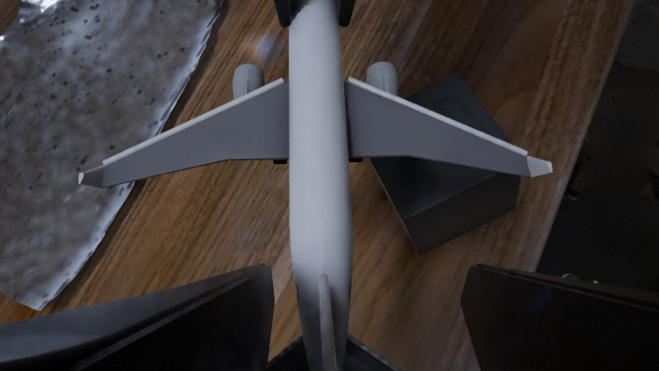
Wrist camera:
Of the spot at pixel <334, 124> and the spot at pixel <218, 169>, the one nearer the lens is the spot at pixel <334, 124>.
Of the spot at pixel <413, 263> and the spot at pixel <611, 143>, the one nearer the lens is the spot at pixel <413, 263>.
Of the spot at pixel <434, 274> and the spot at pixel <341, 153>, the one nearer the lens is the spot at pixel <341, 153>.
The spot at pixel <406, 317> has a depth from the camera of 21.0 cm.
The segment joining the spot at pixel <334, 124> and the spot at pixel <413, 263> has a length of 12.8 cm.
